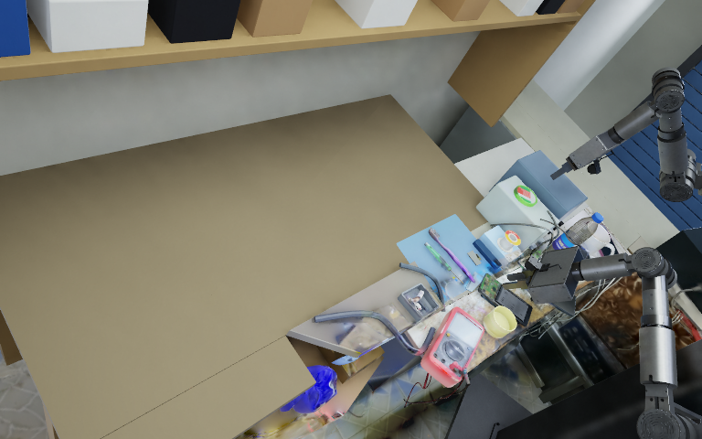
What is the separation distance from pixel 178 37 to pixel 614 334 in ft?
5.709

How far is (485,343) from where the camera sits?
116.5cm

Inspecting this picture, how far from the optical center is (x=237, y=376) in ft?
2.926

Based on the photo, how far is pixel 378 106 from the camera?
1.586 meters

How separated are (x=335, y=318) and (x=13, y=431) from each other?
97.8 centimetres

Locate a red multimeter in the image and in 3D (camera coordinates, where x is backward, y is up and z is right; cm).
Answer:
[454,331], at (-109.4, -24.8, 23.0)

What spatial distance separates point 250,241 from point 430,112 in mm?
1157

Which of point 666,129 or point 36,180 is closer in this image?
point 36,180

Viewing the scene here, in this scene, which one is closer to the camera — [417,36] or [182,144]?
[417,36]

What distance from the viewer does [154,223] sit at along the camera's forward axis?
1.013 m

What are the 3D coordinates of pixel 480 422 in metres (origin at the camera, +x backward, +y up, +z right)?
(-1.833, -0.754, 0.480)

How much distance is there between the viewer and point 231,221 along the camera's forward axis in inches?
42.97

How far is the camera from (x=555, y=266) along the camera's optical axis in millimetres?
1112

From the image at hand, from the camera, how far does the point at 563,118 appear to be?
7.081ft

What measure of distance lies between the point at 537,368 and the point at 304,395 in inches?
55.90

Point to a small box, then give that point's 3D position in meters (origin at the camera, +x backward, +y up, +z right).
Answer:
(485,237), at (-1.365, -0.049, 0.372)

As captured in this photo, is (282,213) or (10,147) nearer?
(10,147)

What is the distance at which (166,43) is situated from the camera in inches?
25.79

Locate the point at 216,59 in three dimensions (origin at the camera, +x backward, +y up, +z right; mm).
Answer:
(-1053, 340, -287)
